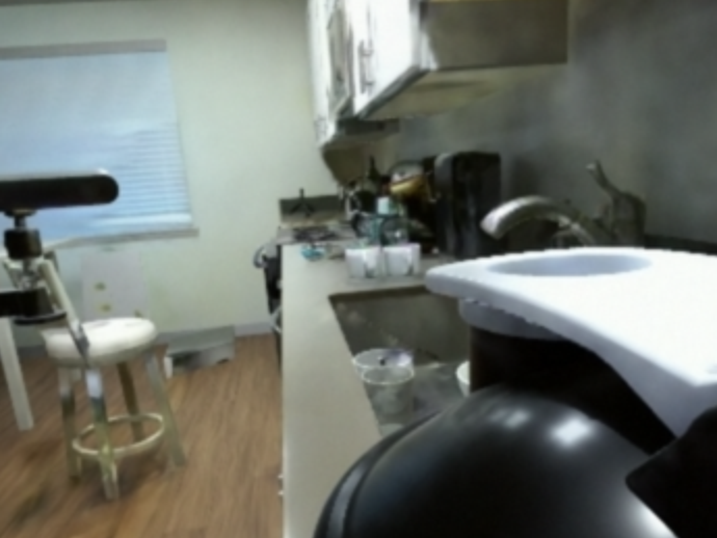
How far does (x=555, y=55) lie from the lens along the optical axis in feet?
4.07

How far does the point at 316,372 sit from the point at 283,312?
0.36 metres

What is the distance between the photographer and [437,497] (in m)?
0.06

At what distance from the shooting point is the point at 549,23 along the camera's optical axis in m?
1.23

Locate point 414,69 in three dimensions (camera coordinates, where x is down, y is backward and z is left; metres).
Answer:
(-0.411, -1.252, -0.117)

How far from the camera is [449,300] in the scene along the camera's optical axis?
1239 mm

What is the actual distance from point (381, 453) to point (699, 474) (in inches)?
2.10

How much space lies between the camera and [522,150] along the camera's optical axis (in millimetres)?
1491

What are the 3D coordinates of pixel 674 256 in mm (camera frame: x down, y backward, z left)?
(-1, -82, -45)

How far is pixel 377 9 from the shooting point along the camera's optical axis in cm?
156.2

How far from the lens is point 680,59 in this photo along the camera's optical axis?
2.963ft

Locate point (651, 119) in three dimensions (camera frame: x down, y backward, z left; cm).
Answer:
(-23.9, -97.6, -48.4)

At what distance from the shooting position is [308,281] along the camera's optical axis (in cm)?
136.5

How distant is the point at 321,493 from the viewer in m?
0.43

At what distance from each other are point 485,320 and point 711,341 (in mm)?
30

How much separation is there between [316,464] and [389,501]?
0.43 metres
